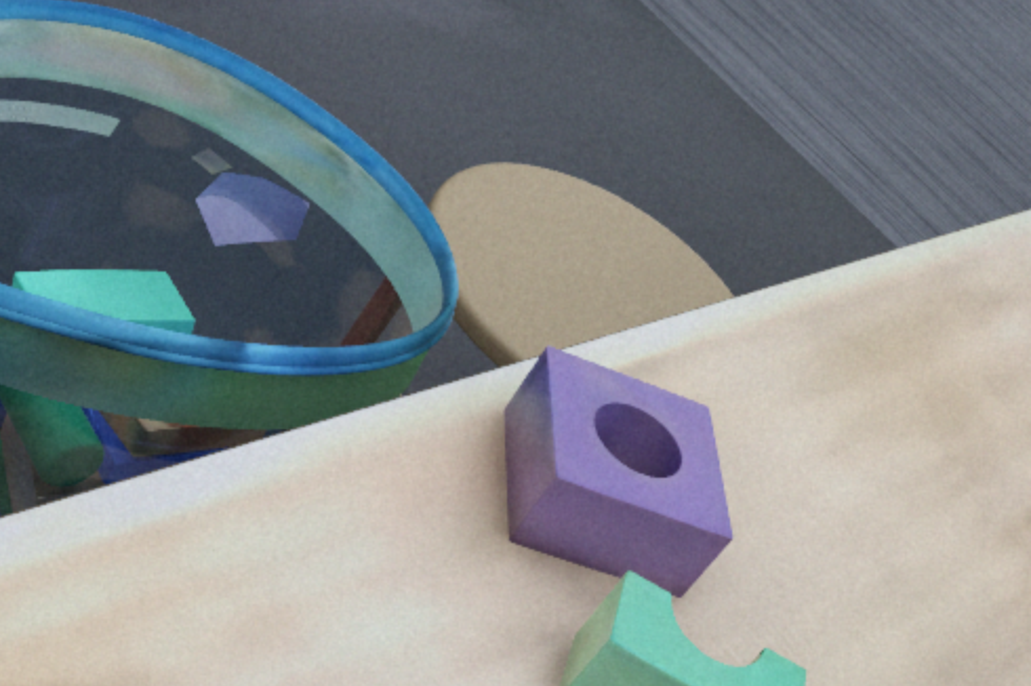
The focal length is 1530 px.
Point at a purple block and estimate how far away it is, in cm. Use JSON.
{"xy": [598, 495], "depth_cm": 55.5}
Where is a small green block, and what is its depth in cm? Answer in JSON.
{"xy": [642, 682], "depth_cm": 51.1}
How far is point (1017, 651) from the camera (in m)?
0.690
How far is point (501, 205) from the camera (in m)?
1.363
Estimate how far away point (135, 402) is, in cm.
64.6
